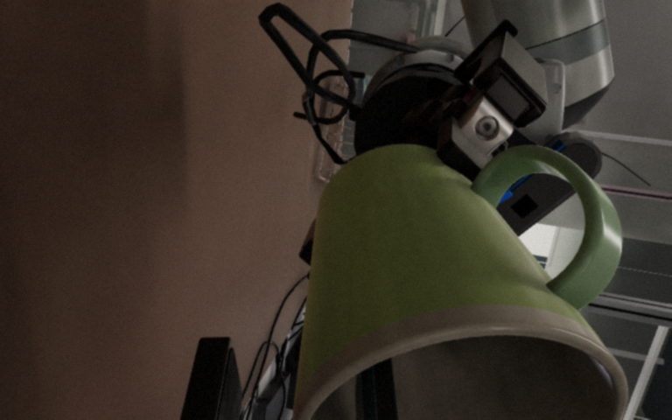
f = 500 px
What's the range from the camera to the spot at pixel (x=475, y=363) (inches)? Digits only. 6.2
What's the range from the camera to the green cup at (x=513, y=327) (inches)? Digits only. 3.6
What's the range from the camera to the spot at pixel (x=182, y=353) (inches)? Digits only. 23.1
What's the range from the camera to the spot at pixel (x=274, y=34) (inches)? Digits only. 8.8
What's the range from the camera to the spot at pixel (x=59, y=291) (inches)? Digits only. 14.8
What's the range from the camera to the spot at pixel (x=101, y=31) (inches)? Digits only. 14.8
